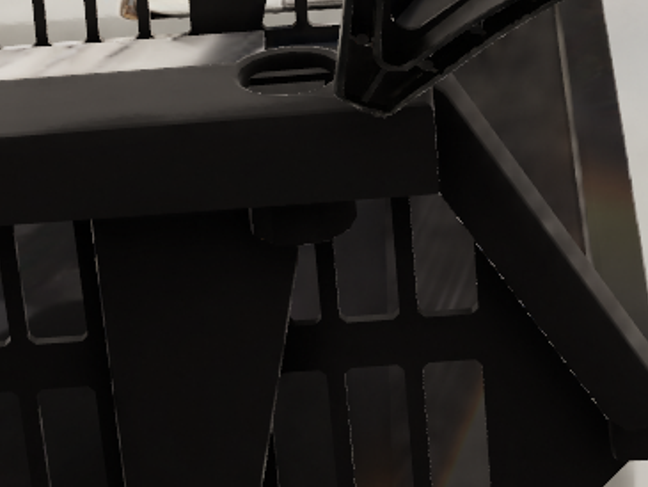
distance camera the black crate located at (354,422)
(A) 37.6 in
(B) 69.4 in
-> A
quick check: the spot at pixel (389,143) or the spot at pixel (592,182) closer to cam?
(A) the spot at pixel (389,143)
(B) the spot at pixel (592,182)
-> A
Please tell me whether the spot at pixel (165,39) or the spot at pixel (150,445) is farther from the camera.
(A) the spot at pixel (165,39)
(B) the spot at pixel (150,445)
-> A
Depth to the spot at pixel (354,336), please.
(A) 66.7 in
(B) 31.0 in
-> B
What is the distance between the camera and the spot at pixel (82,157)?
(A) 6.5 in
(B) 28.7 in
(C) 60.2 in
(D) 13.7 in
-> B
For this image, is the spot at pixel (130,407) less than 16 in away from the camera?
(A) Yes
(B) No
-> B
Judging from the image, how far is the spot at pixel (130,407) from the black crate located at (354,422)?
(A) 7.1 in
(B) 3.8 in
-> A
